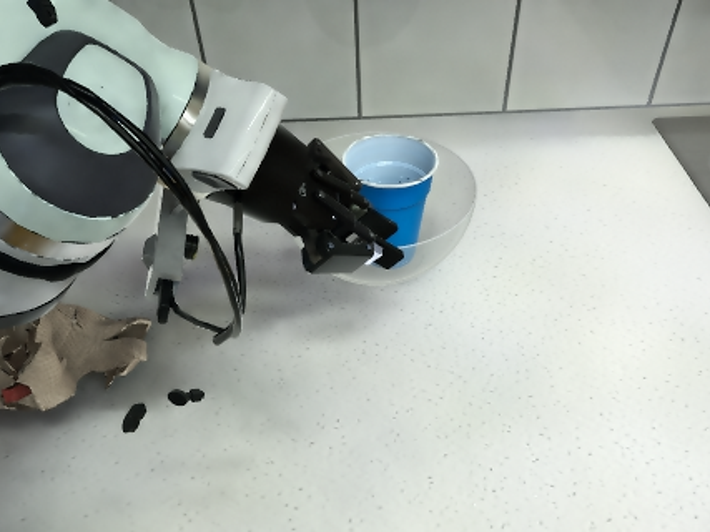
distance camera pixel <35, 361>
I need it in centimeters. 50.0 cm.
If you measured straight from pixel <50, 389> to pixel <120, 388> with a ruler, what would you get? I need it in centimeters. 7.2 cm.
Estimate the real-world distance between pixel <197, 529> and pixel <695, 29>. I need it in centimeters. 82.3 cm.
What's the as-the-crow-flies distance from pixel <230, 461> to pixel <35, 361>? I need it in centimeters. 17.1 cm.
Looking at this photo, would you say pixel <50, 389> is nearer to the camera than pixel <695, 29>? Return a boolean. True
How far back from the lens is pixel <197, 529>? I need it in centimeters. 47.6 cm.
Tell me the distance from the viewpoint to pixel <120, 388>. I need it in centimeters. 57.3 cm.
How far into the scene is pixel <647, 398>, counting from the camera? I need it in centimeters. 54.6 cm.
